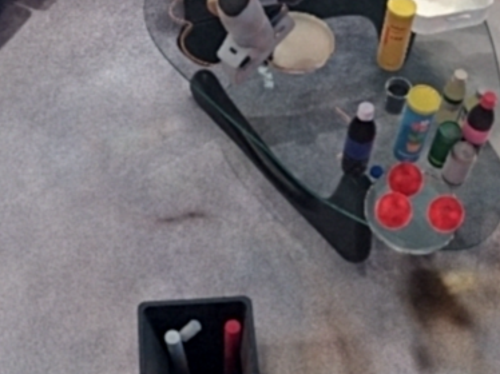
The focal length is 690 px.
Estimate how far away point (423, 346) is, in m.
1.734
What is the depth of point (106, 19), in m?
2.216
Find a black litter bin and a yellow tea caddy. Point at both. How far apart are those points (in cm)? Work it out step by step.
Black litter bin: pixel (218, 363), depth ≈ 164.3 cm
Yellow tea caddy: pixel (400, 11), depth ≈ 151.7 cm
Gap in the image plane ≈ 93.3 cm
Depth gap = 164.3 - 151.7 = 12.6 cm
Distance = sqrt(gap in the image plane^2 + depth gap^2) = sqrt(93.3^2 + 12.6^2) = 94.1 cm
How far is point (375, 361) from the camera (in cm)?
170.6
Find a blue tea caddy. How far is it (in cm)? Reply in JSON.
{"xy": [420, 127], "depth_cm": 142.4}
